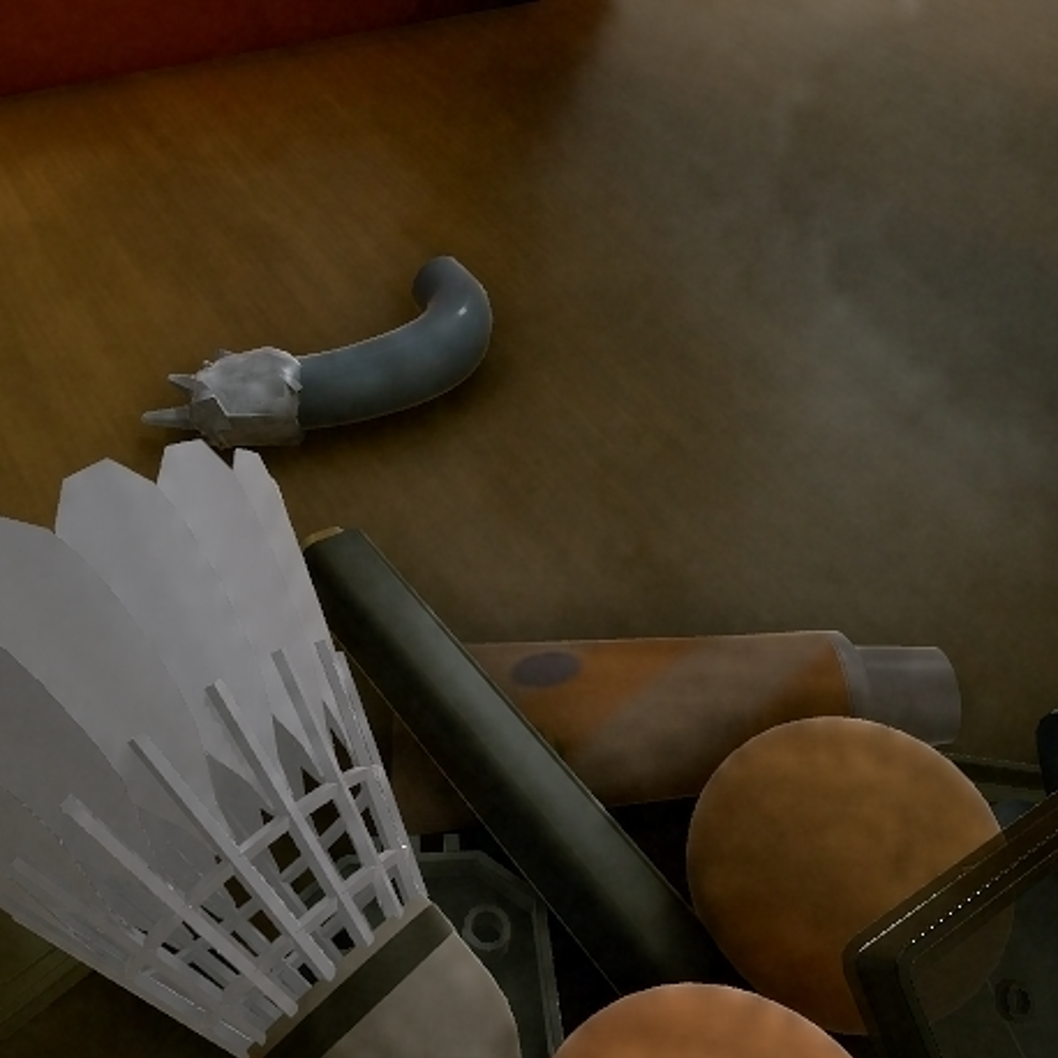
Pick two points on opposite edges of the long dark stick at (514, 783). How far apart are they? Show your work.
True span ≈ 1.4 cm
Endpoints: (476, 815), (554, 751)
Span in the image = sqrt((554 - 476)^2 + (815 - 751)^2) = 101 px
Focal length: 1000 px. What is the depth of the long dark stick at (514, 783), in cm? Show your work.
Depth = focal length * true span / span in the image = 1000 * 1.4 / 101 = 13.9 cm
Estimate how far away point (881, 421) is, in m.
0.220
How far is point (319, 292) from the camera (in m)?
0.240
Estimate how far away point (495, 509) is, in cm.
19.4
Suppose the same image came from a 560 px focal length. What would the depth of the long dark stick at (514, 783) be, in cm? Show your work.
Depth = focal length * true span / span in the image = 560 * 1.4 / 101 = 7.8 cm
